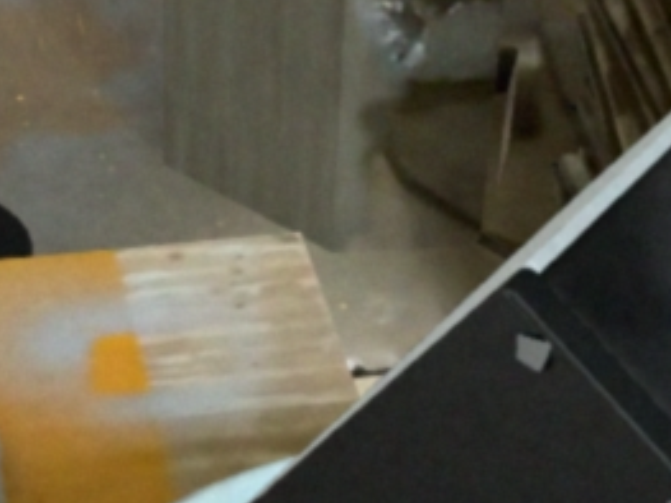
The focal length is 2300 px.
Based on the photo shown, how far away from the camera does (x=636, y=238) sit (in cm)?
29.5

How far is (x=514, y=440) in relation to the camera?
0.285 meters

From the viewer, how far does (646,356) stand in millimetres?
283

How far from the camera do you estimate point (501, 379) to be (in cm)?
28.2

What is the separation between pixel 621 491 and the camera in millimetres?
280
